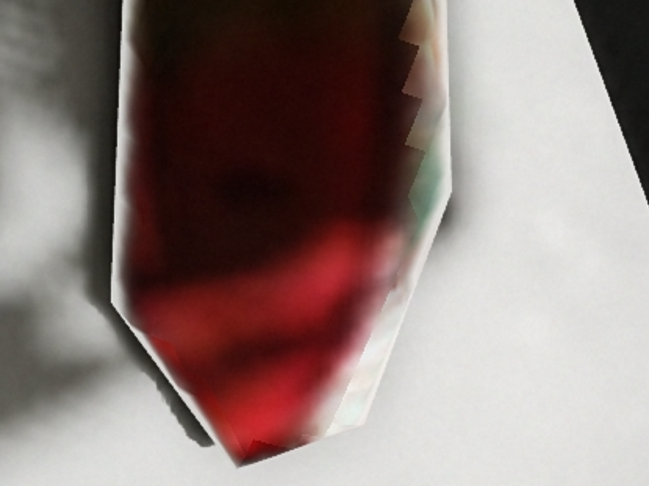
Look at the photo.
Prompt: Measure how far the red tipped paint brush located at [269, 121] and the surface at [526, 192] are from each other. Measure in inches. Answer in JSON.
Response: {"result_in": 1.1}

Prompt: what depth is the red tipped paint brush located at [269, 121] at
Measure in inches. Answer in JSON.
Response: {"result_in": 4.7}

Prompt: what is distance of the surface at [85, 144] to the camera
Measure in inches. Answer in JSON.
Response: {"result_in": 5.2}

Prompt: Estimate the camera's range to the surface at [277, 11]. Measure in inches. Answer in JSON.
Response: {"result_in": 4.6}

